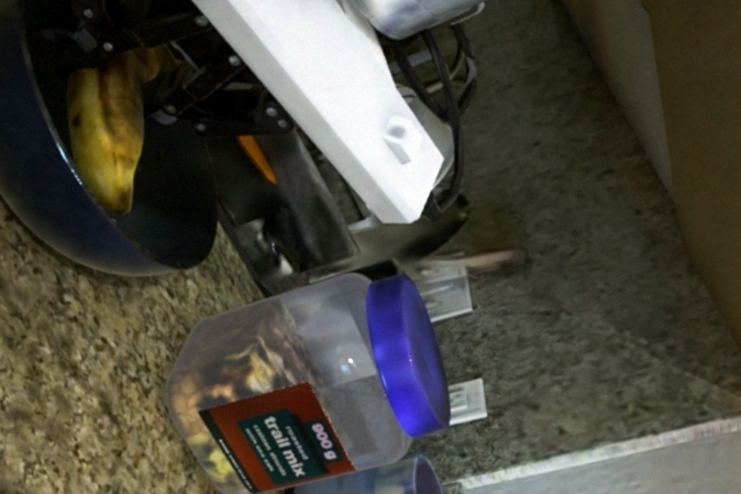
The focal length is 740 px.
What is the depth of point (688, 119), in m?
0.790
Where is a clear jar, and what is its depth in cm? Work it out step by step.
Location: (307, 418)
Edges: (172, 420), (376, 366)
Span in pixels = sqrt((376 - 172)^2 + (420 - 366)^2) = 211 px
True span ≈ 14.5 cm
Distance = focal length * true span / span in pixels = 740 * 14.5 / 211 = 50.9 cm
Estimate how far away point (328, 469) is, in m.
0.514
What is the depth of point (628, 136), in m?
1.274
